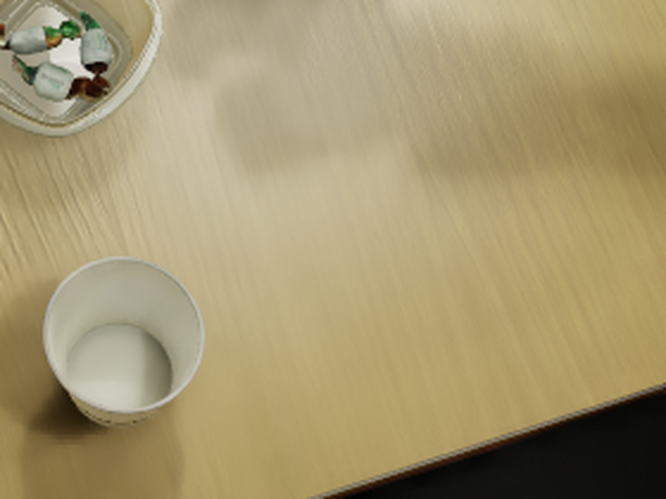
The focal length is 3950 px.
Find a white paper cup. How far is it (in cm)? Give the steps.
Position in the image: (151, 333)
Edge pixels: (76, 269), (170, 401)
Apparent size = sqrt((170 - 76)^2 + (401 - 269)^2) = 162 px
Real size: about 9.2 cm
Depth = focal length * real size / apparent size = 3950 * 9.2 / 162 = 224.3 cm
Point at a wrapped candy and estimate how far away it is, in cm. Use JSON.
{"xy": [98, 46], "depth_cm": 233.0}
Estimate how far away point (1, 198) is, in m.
2.326
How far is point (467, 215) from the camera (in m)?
2.325
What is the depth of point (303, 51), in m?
2.354
